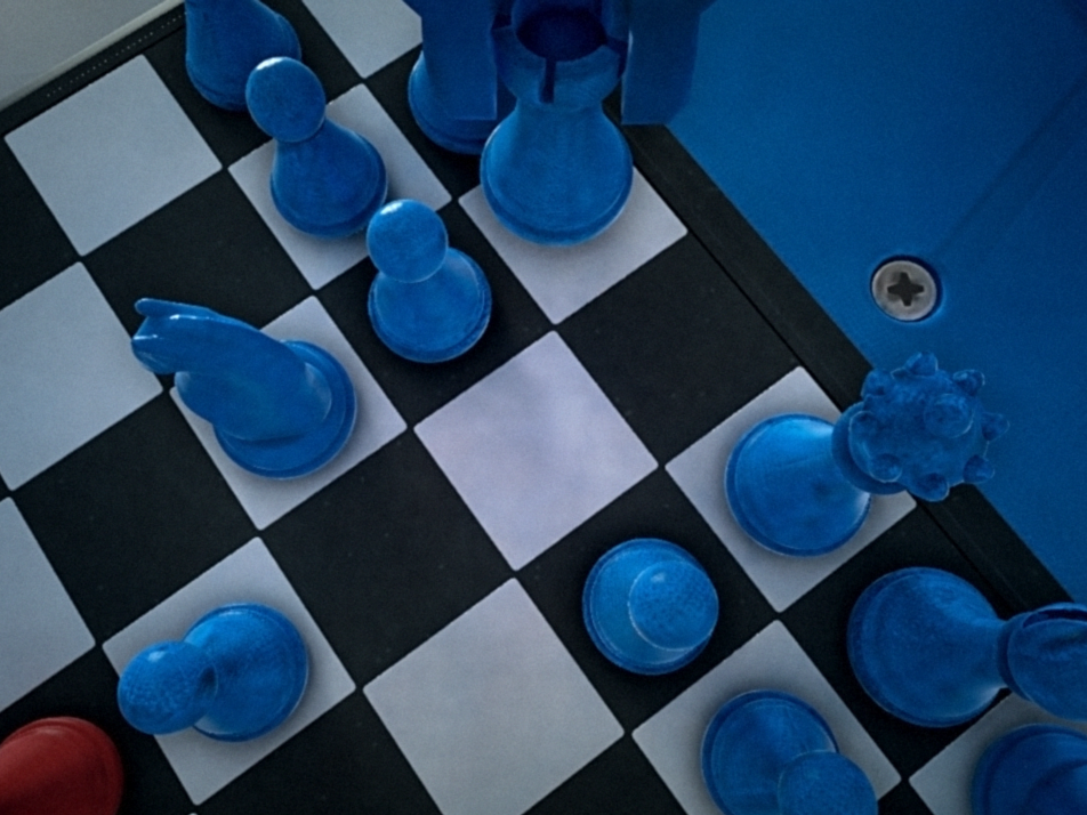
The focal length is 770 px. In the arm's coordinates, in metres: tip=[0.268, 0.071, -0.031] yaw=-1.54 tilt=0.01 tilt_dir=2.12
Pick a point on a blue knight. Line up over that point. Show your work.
Blue knight: at (302, 389)
Going straight down, the gripper lands at: (478, 221)
Error right in the image ≈ -0.015 m
Error up in the image ≈ -0.028 m
Image right, in the arm's axes = (cos(yaw), sin(yaw)) = (cos(-1.54), sin(-1.54)) = (0.031, -1.000)
Image up, in the arm's axes = (-sin(yaw), cos(yaw)) = (1.000, 0.031)
Move = error right * image right + error up * image up = -0.015 * (0.031, -1.000) + (-0.028) * (1.000, 0.031) = (-0.028, 0.014) m
Goal = tip + move = (0.268, 0.071) + (-0.028, 0.014) = (0.240, 0.085) m
Distance to move = sqrt((-0.028)^2 + 0.014^2) = 0.031 m
Lined up already (within 0.02 m)? 0.031 >= 0.02, so no
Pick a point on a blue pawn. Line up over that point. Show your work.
Blue pawn: at (234, 699)
Going straight down, the gripper lands at: (478, 221)
Error right in the image ≈ -0.020 m
Error up in the image ≈ -0.058 m
Image right, in the arm's axes = (cos(yaw), sin(yaw)) = (cos(-1.54), sin(-1.54)) = (0.031, -1.000)
Image up, in the arm's axes = (-sin(yaw), cos(yaw)) = (1.000, 0.031)
Move = error right * image right + error up * image up = -0.020 * (0.031, -1.000) + (-0.058) * (1.000, 0.031) = (-0.059, 0.018) m
Goal = tip + move = (0.268, 0.071) + (-0.059, 0.018) = (0.209, 0.089) m
Distance to move = sqrt((-0.059)^2 + 0.018^2) = 0.062 m
Lined up already (within 0.02 m)? 0.062 >= 0.02, so no
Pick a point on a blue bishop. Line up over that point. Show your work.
Blue bishop: at (950, 629)
Going straight down, the gripper lands at: (478, 221)
Error right in the image ≈ 0.051 m
Error up in the image ≈ -0.048 m
Image right, in the arm's axes = (cos(yaw), sin(yaw)) = (cos(-1.54), sin(-1.54)) = (0.031, -1.000)
Image up, in the arm's axes = (-sin(yaw), cos(yaw)) = (1.000, 0.031)
Move = error right * image right + error up * image up = 0.051 * (0.031, -1.000) + (-0.048) * (1.000, 0.031) = (-0.046, -0.052) m
Goal = tip + move = (0.268, 0.071) + (-0.046, -0.052) = (0.222, 0.019) m
Distance to move = sqrt((-0.046)^2 + (-0.052)^2) = 0.069 m
Lined up already (within 0.02 m)? 0.069 >= 0.02, so no
